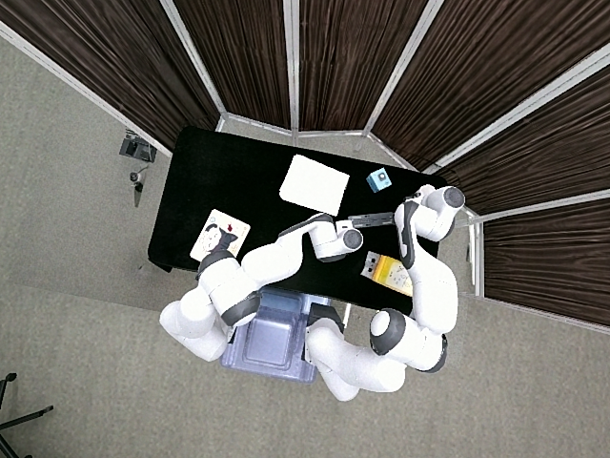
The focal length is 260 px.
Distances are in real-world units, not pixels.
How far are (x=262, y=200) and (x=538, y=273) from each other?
1.416 metres

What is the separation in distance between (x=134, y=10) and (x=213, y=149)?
567 millimetres

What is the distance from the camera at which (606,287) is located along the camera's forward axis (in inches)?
39.42

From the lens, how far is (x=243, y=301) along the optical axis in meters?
0.665

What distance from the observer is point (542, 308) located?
1265mm

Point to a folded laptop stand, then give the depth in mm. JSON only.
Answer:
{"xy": [358, 223], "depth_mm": 1288}

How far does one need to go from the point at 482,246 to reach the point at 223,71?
187.9 cm

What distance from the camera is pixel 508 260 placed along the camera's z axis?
1.485 metres

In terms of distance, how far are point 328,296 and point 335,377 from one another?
44.0 cm

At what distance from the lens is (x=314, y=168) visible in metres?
1.315

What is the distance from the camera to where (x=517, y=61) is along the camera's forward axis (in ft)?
2.781

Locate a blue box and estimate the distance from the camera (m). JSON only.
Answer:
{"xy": [383, 180], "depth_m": 1.249}

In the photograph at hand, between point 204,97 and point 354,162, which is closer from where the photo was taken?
point 354,162

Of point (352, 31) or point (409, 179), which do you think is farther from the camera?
point (409, 179)

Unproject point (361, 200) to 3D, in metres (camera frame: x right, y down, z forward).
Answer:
(0.285, -0.141, 1.309)

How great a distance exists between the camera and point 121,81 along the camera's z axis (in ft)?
3.062

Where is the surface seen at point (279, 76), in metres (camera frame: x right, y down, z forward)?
(-0.126, -0.761, 1.306)

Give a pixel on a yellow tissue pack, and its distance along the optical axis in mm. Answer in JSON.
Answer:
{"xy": [384, 274], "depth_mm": 1197}

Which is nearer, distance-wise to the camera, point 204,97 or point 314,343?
point 314,343

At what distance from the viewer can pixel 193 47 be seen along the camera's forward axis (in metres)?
1.224
